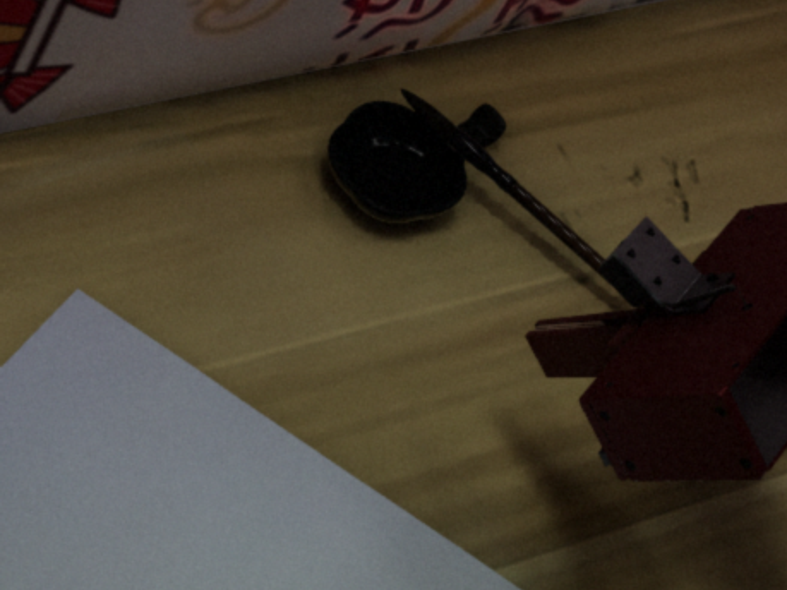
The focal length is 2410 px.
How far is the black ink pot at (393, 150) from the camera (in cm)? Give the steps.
Physical span: about 6.9 cm
Edges: (346, 117), (442, 213)
Span in pixels = sqrt((442 - 346)^2 + (213 - 117)^2) = 136 px
Distance from the camera = focal length * physical span / span in pixels = 2410 * 6.9 / 136 = 122.3 cm
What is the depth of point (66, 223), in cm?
112.3
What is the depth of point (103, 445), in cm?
106.2
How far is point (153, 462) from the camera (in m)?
1.065
